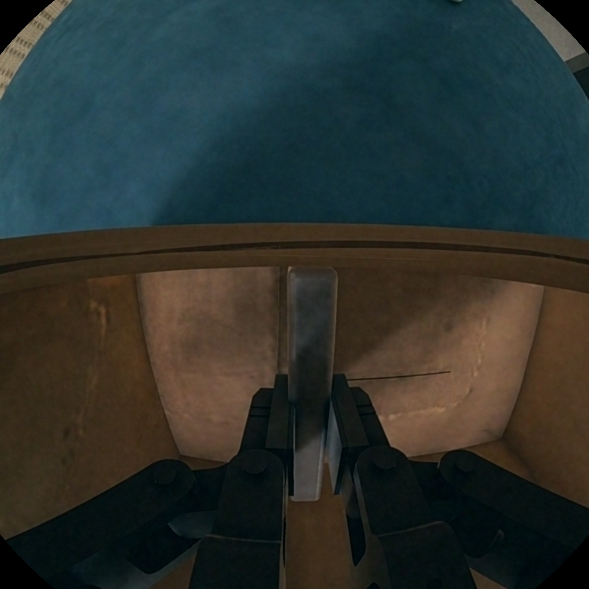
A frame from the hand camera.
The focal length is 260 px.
The spot at x=447, y=362 appears at a camera distance of 115 mm.
The spot at x=516, y=351 appears at a camera distance of 115 mm.
The spot at x=456, y=502 appears at a camera distance of 35 mm.
The spot at x=245, y=321 appears at a camera distance of 107 mm.
The spot at x=182, y=322 appears at a camera distance of 107 mm.
The spot at x=72, y=388 appears at a camera distance of 61 mm.
